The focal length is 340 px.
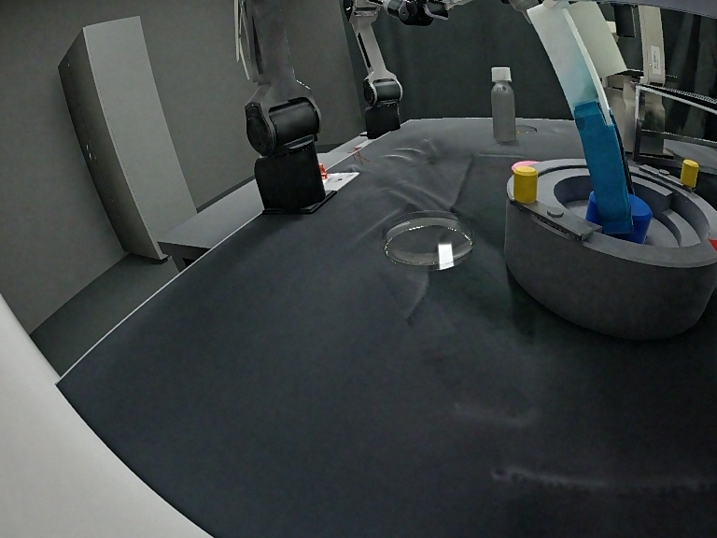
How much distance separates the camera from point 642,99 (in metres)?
0.391

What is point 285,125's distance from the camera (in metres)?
0.405

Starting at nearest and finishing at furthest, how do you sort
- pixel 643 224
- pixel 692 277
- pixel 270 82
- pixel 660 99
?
pixel 692 277
pixel 643 224
pixel 270 82
pixel 660 99

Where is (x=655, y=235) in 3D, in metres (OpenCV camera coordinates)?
(0.268, -0.030, 0.219)

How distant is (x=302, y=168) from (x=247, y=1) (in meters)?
0.246

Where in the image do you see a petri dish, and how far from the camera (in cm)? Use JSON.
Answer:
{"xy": [412, 235], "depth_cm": 35.3}

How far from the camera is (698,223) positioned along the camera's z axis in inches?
7.39

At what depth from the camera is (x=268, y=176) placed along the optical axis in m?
0.461

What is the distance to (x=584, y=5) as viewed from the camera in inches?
5.89

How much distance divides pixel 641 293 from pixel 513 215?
118 mm

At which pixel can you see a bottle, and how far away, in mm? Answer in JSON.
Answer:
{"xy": [506, 95], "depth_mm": 577}

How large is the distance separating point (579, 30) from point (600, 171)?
11.0cm

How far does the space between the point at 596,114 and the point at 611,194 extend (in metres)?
0.058

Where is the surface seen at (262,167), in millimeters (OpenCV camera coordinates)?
(-138, -147, 459)

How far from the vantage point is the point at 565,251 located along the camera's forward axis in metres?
0.193

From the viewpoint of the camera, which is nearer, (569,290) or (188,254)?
(569,290)

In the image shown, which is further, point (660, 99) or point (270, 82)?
point (660, 99)

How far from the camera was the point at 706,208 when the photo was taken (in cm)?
18.1

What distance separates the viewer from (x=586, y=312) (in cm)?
19.5
